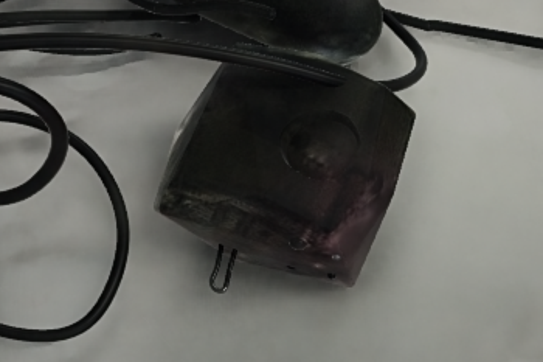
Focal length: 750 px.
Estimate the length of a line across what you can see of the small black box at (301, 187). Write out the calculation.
True size ≈ 6.6 cm
Edge pixels: (175, 133), (381, 222)
Size in the image = √((381 - 175)² + (222 - 133)²) = 224 px
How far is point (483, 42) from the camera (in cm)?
28.4
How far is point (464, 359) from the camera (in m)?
0.230
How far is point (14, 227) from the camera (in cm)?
25.4
